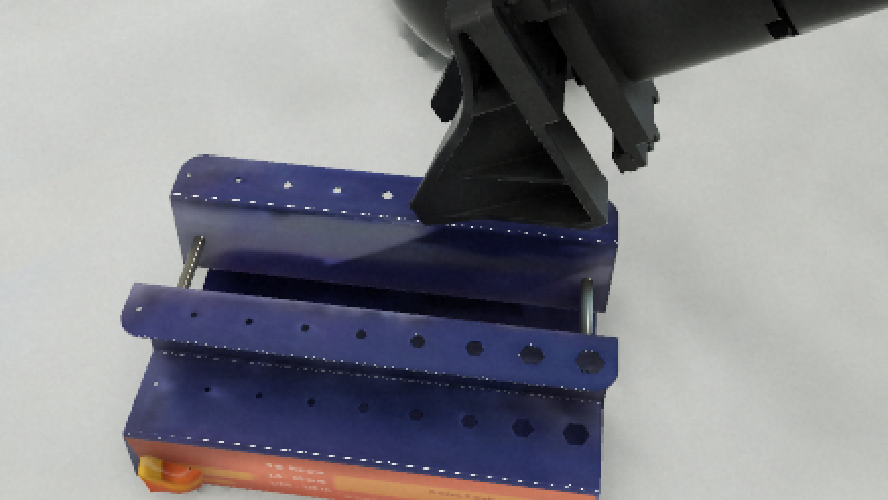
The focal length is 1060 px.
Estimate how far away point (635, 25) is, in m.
0.340
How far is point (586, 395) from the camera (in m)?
0.430
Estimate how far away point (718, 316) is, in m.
0.505
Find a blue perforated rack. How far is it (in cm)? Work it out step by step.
Pixel: (311, 344)
Edge pixels: (120, 317), (617, 362)
Span in pixels = √((617 − 120)² + (362 − 317)²) = 499 px
Real span ≈ 18.7 cm
Distance from the camera = focal length × real span ÷ span in pixels = 1060 × 18.7 ÷ 499 = 39.7 cm
